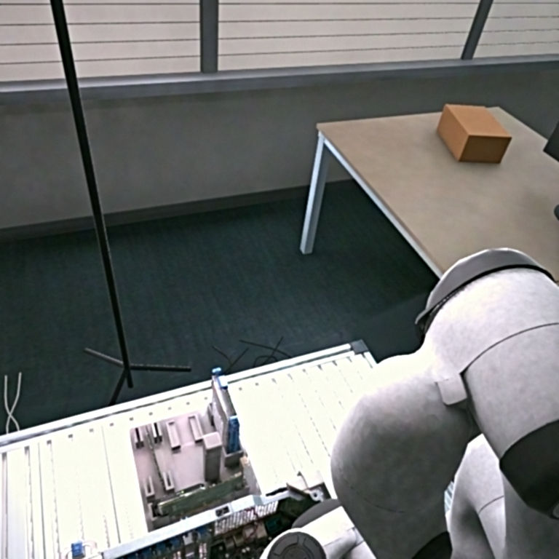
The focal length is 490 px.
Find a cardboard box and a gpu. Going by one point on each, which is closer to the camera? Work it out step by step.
Cardboard box: at (466, 129), depth ≈ 208.3 cm
Gpu: at (184, 497), depth ≈ 82.9 cm
Compare the depths: 82.9 < 208.3
Closer: gpu
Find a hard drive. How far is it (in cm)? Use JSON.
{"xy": [221, 397], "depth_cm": 89.8}
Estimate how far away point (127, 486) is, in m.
0.916
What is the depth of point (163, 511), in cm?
83.0
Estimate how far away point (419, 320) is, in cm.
42.8
